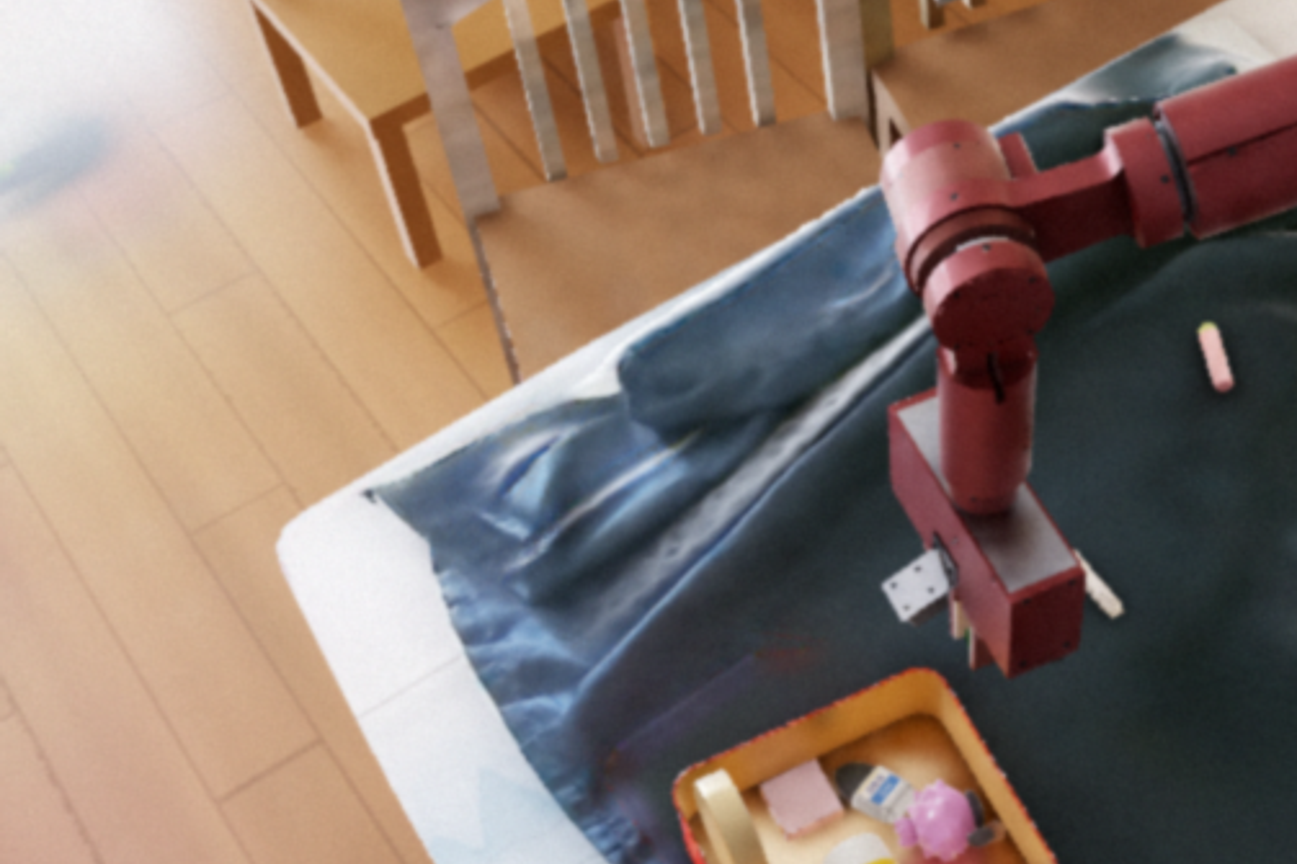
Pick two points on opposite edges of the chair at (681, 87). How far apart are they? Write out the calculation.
Real size ≈ 41.3 cm
Edge pixels: (446, 157), (861, 35)
Size in the image = √((861 − 446)² + (157 − 35)²) = 433 px
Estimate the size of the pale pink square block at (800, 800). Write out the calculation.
Real size ≈ 3.9 cm
Edge pixels: (772, 814), (829, 786)
Size in the image = √((829 − 772)² + (814 − 786)²) = 64 px
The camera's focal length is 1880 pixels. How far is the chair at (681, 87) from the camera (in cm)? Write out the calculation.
Depth = focal length × real size ÷ size in the image = 1880 × 41.3 ÷ 433 = 179.3 cm
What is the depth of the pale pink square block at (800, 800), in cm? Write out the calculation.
Depth = focal length × real size ÷ size in the image = 1880 × 3.9 ÷ 64 = 114.6 cm
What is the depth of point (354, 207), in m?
2.471
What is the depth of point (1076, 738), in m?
1.149
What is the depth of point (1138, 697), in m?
1.163
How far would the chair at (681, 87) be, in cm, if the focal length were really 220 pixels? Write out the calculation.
Depth = focal length × real size ÷ size in the image = 220 × 41.3 ÷ 433 = 21.0 cm
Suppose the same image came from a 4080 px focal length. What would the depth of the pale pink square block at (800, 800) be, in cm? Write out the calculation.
Depth = focal length × real size ÷ size in the image = 4080 × 3.9 ÷ 64 = 248.6 cm
